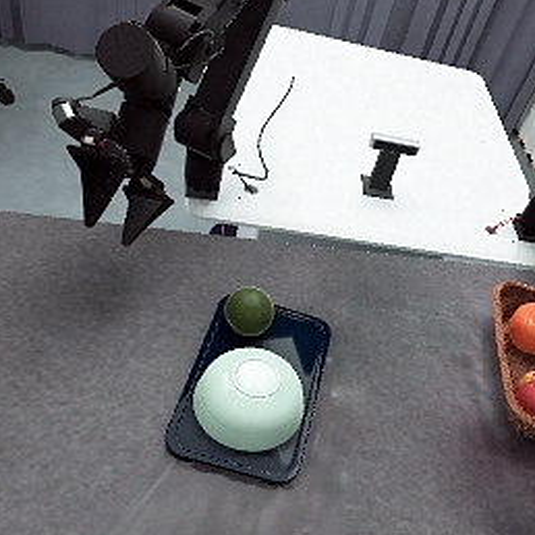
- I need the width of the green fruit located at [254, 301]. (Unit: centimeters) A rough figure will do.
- 6 centimeters
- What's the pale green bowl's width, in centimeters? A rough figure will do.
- 13 centimeters
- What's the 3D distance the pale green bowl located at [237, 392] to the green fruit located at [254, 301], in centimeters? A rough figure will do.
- 14 centimeters
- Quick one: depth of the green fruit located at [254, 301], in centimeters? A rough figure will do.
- 78 centimeters
